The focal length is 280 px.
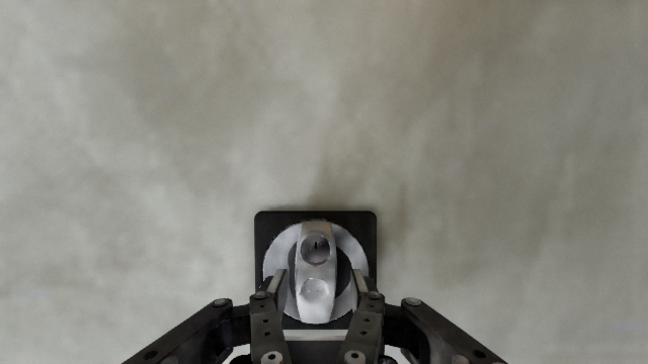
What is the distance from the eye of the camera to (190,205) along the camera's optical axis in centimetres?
19.8

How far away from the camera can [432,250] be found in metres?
0.201

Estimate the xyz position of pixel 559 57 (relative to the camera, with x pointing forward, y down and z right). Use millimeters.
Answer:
(194, -88, 165)

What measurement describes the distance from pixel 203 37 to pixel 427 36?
0.156 metres

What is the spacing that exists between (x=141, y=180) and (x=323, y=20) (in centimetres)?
17.1

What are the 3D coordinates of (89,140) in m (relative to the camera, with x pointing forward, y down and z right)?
(0.195, -0.030, -0.165)

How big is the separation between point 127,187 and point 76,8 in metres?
0.127

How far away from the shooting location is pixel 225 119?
7.68 inches

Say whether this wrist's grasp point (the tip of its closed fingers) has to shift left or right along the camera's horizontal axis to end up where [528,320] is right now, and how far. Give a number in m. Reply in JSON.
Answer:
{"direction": "right", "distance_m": 0.154}

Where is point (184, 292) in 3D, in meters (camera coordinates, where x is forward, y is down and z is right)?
(0.202, 0.081, -0.101)

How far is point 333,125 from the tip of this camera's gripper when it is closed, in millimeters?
108

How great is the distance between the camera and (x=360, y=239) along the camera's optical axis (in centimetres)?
19.6

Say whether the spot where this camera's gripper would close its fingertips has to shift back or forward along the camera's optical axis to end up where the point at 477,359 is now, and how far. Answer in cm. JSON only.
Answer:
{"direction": "back", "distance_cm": 9.2}

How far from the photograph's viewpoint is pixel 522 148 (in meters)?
0.198

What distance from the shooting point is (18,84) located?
0.193 metres

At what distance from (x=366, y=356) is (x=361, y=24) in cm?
19.5

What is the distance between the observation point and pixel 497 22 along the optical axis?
7.59 inches

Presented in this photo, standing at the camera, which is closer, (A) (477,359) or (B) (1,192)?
(A) (477,359)

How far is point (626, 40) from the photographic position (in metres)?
0.194

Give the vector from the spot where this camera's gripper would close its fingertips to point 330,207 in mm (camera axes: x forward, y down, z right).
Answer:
(12, -49, 8)

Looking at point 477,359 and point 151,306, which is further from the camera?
point 151,306

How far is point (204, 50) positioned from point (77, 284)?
0.630 feet

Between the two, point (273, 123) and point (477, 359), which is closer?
point (477, 359)

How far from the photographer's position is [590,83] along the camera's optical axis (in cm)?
19.5

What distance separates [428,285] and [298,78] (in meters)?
0.176
